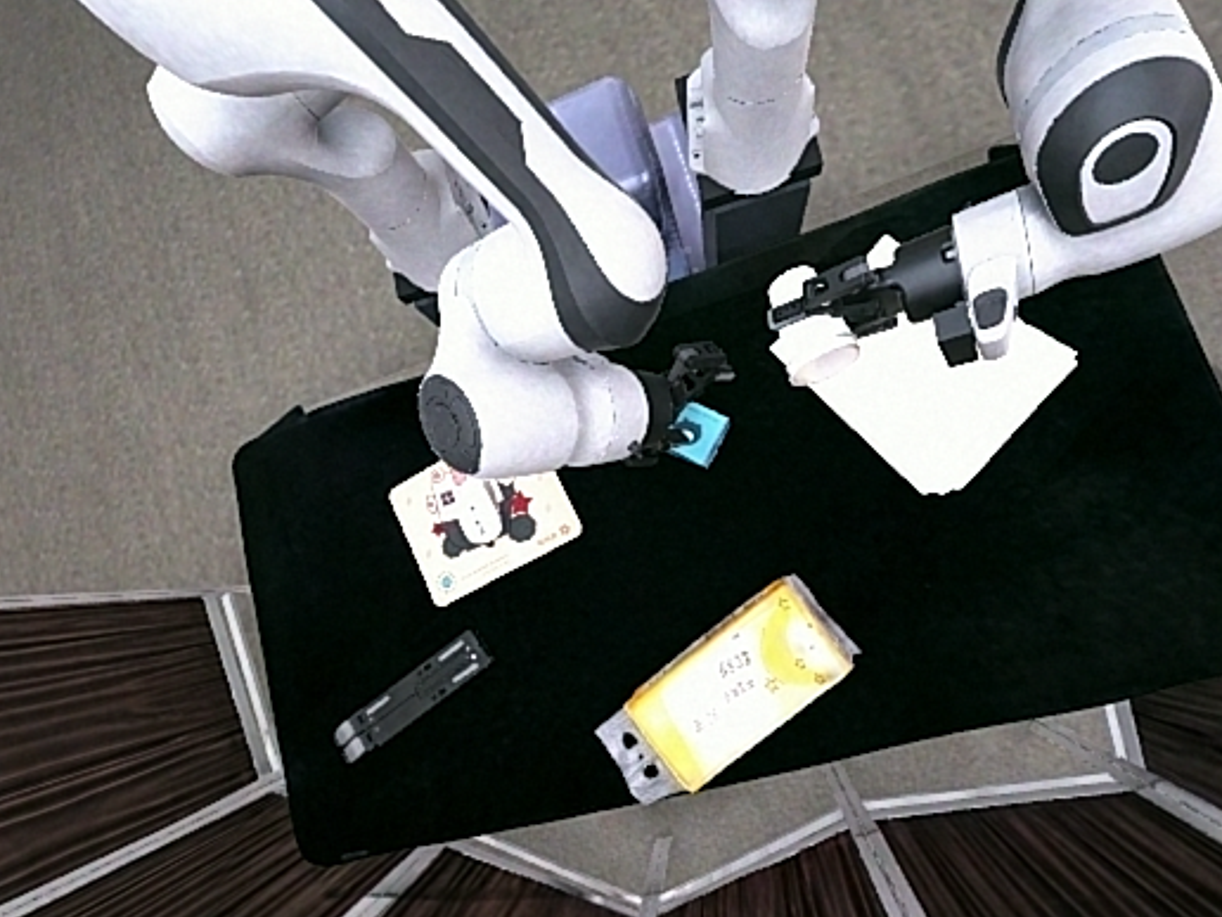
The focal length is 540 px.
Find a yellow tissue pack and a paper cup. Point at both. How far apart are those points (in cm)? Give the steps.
Yellow tissue pack: at (697, 738), depth ≈ 67.0 cm
Paper cup: at (811, 370), depth ≈ 60.1 cm
Difference in the image plane ≈ 44.9 cm
Depth difference = 67.0 − 60.1 = 6.9 cm
Total distance = √(difference in the image plane² + depth difference²) = √(44.9² + 6.9²) = 45.4 cm
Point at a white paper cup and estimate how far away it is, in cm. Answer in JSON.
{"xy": [813, 330], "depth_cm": 54.1}
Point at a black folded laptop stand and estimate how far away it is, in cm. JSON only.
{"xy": [460, 659], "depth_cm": 81.2}
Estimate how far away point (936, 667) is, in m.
0.702
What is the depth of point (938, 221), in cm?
74.9
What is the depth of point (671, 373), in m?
0.525
